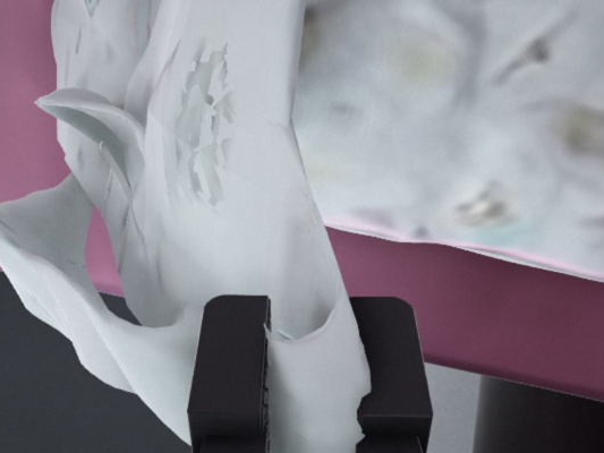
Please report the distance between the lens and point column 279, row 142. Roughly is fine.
9 cm

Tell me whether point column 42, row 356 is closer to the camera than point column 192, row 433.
No

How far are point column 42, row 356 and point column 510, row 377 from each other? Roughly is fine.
125 cm

